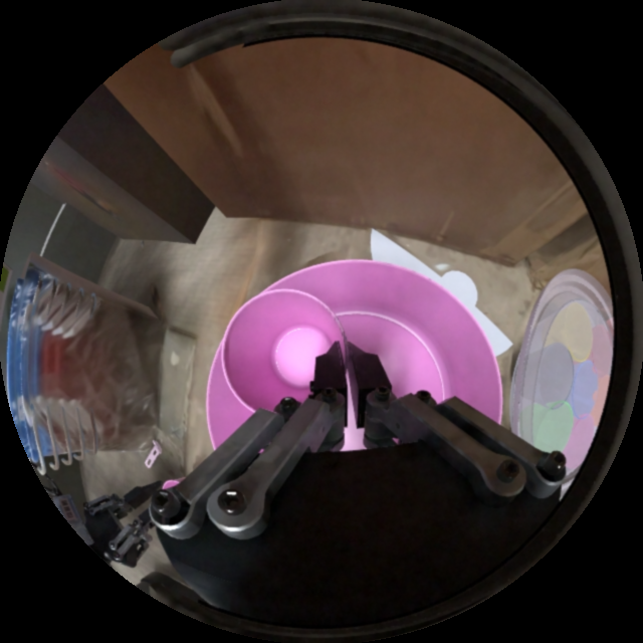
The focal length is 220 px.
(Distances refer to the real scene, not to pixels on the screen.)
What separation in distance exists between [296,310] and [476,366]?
0.162 metres

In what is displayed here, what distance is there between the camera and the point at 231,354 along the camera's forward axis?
14.0 cm

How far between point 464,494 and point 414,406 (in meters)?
0.027

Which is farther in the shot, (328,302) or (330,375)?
(328,302)

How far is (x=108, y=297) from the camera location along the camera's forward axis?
0.661ft

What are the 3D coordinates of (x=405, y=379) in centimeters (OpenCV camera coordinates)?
(8.8, 6.0, 21.7)

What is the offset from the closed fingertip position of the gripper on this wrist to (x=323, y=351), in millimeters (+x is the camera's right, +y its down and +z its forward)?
(-11, 12, 55)

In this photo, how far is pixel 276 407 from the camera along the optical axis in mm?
66

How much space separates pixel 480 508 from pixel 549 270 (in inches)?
12.92

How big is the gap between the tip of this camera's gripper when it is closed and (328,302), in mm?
100

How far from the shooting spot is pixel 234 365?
5.55 inches

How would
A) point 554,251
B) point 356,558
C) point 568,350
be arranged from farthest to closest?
point 554,251, point 568,350, point 356,558

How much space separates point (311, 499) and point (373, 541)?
0.015 metres

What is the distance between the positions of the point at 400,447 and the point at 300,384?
0.151m

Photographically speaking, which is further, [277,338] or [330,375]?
[277,338]

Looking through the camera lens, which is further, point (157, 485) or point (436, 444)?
point (157, 485)

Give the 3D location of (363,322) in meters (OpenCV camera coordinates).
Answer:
(0.045, 0.001, 0.237)

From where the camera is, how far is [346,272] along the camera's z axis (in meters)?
0.187

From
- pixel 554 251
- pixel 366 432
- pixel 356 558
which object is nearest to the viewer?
pixel 356 558

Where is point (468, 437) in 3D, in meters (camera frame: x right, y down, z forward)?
(0.033, 0.026, 0.038)

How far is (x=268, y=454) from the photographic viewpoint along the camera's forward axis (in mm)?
40

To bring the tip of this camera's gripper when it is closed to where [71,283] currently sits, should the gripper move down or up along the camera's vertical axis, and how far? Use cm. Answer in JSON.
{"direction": "up", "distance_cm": 5.9}

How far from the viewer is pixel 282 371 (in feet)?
0.637

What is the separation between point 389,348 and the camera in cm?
22.6

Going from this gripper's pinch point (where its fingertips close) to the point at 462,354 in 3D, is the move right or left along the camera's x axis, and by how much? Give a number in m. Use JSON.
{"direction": "right", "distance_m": 0.118}

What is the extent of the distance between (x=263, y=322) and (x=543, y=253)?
345 millimetres

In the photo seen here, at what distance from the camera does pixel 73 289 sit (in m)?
0.139
